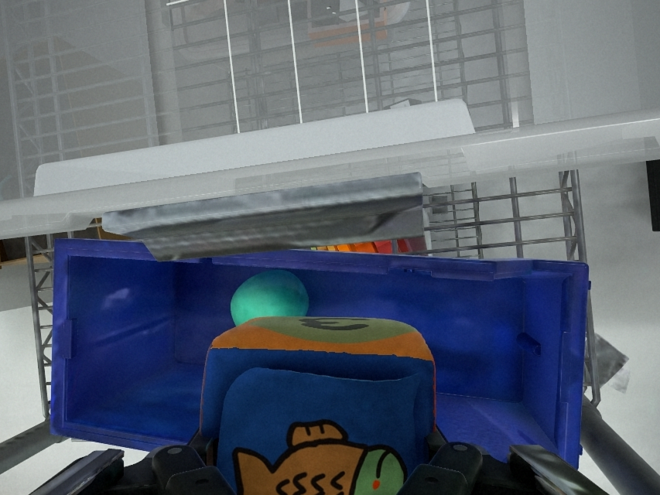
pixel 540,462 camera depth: 4.6 inches
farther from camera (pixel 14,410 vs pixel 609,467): pixel 14,410
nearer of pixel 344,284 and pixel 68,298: pixel 68,298
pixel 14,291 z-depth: 45.5 inches
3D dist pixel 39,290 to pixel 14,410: 46.1 inches
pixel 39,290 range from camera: 18.1 inches
